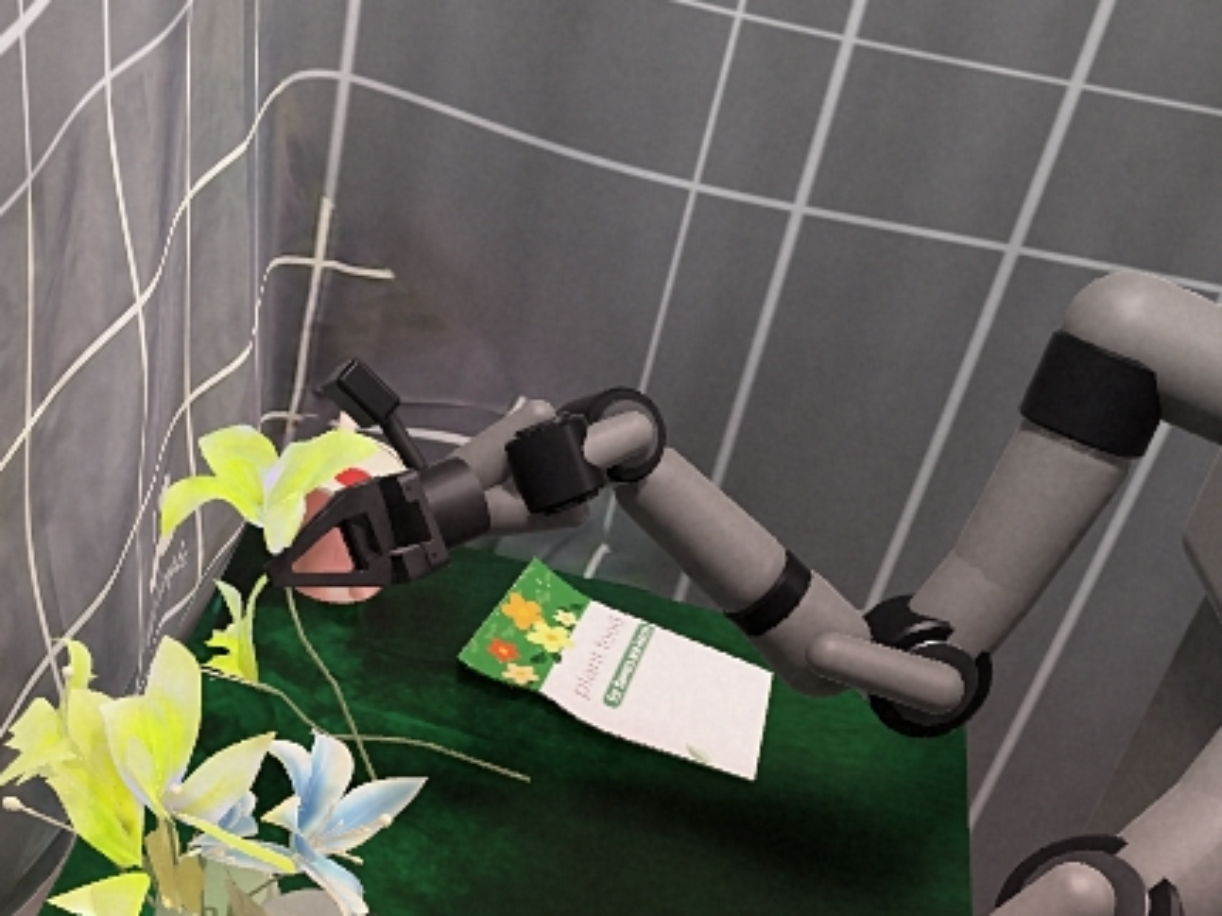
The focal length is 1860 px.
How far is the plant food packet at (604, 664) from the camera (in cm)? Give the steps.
Physical span ≈ 25.2 cm
Endpoints: (493, 611), (761, 739)
Span in pixels = √((761 - 493)² + (739 - 611)²) = 297 px
Distance from the camera = focal length × physical span / span in pixels = 1860 × 25.2 / 297 = 157.8 cm
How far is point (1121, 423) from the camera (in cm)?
121.7
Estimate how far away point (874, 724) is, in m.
1.599
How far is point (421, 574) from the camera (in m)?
1.166
